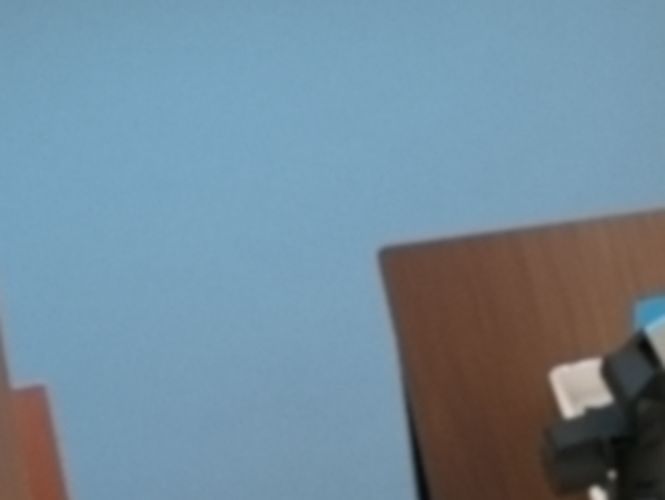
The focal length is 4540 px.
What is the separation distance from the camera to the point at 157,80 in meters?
6.19

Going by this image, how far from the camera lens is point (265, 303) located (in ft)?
19.13

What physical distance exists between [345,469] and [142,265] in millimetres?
482

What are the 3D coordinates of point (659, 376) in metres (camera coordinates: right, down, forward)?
(0.301, 0.116, 4.159)

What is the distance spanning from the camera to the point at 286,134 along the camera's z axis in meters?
6.08

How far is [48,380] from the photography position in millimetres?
5765

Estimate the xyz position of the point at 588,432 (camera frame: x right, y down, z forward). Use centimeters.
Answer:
(23.8, 16.9, 420.4)

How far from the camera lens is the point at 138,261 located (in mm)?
5916

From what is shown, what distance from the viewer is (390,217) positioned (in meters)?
5.93

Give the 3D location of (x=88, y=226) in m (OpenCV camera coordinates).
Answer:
(-0.320, -0.031, 5.977)

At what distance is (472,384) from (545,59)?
158.0cm

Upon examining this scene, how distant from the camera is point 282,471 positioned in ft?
18.37

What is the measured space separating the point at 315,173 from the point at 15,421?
1.40 meters

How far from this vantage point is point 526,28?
619.1 cm

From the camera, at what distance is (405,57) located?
6.17 meters
